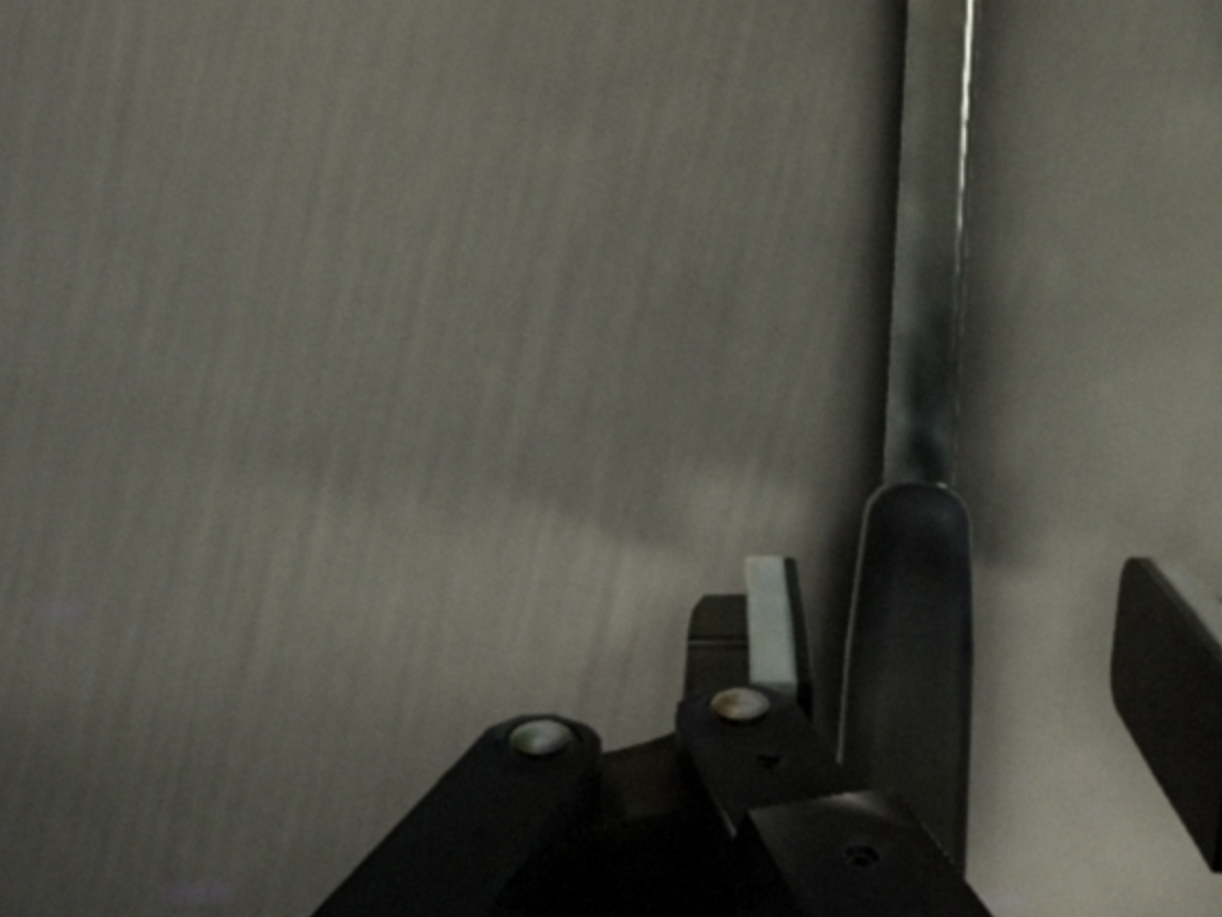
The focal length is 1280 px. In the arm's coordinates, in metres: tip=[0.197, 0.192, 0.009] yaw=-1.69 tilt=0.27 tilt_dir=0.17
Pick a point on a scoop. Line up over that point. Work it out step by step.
Scoop: pixel (930, 608)
Spot straight below the gripper: (943, 605)
Gap right in the image ~ -0.002 m
Gap up in the image ~ -0.001 m
Image right, in the arm's axes = (cos(yaw), sin(yaw)) = (cos(-1.69), sin(-1.69)) = (-0.119, -0.993)
Image up, in the arm's axes = (-sin(yaw), cos(yaw)) = (0.993, -0.119)
Move = gap right * image right + gap up * image up = -0.002 * (-0.119, -0.993) + (-0.001) * (0.993, -0.119) = (-0.001, 0.002) m
Target = tip + move = (0.197, 0.192) + (-0.001, 0.002) = (0.196, 0.194) m
Distance to move = sqrt((-0.001)**2 + 0.002**2) = 0.002 m
Already lined up (within 0.02 m)? 0.002 < 0.02, so yes
